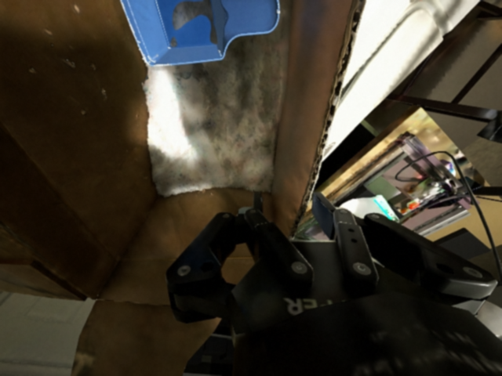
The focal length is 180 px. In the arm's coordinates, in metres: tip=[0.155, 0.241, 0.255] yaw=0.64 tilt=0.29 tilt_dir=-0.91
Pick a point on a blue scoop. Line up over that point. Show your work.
Blue scoop: pixel (148, 26)
Where the gripper would land: (270, 134)
Offset right in the picture: about -0.130 m
Offset up in the picture: about 0.135 m
Picture right, in the arm's axes = (cos(yaw), sin(yaw)) = (cos(0.64), sin(0.64)) = (0.802, 0.597)
Picture up, in the arm's axes = (-sin(yaw), cos(yaw)) = (-0.597, 0.802)
Move = offset right * picture right + offset up * picture up = -0.130 * (0.802, 0.597) + 0.135 * (-0.597, 0.802) = (-0.185, 0.031) m
Target = tip + move = (0.155, 0.241) + (-0.185, 0.031) = (-0.030, 0.272) m
Distance to move = sqrt((-0.185)^2 + 0.031^2) = 0.188 m
Lined up before moving (within 0.02 m)? 0.188 >= 0.02, so no
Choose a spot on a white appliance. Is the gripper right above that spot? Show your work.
White appliance: pixel (403, 44)
Where the gripper would land: (270, 134)
Offset right in the picture: about 0.210 m
Offset up in the picture: about 0.122 m
Picture right, in the arm's axes = (cos(yaw), sin(yaw)) = (cos(0.64), sin(0.64)) = (0.802, 0.597)
Picture up, in the arm's axes = (-sin(yaw), cos(yaw)) = (-0.597, 0.802)
Move = offset right * picture right + offset up * picture up = 0.210 * (0.802, 0.597) + 0.122 * (-0.597, 0.802) = (0.096, 0.223) m
Target = tip + move = (0.155, 0.241) + (0.096, 0.223) = (0.251, 0.464) m
Distance to move = sqrt(0.096^2 + 0.223^2) = 0.243 m
Lined up (within 0.02 m)? 0.243 >= 0.02, so no
